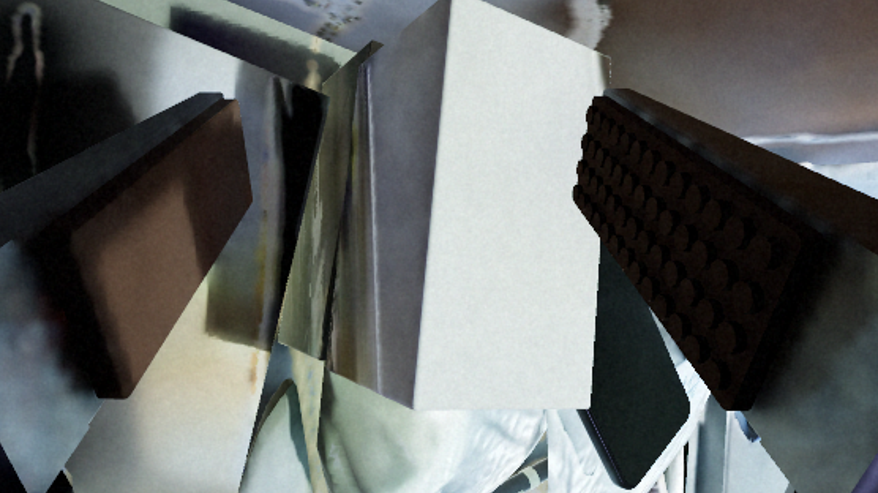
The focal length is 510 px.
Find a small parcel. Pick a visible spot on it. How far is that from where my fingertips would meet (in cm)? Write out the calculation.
Where the fingertips would meet: pixel (409, 141), depth ≈ 10.0 cm
Small parcel: pixel (454, 225), depth ≈ 14.4 cm
Ahead = object depth - fingertip depth = 14.4 - 10.0 = 4.4 cm
Right of the fingertips ≈ 1.5 cm
Down from the fingertips ≈ 1.4 cm
Straight-line distance = sqrt(ahead^2 + right^2 + down^2) = sqrt(4.4^2 + 1.5^2 + 1.4^2) = 4.9 cm
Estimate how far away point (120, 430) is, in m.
0.173
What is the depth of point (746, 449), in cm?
35.4
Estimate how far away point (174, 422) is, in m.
0.181
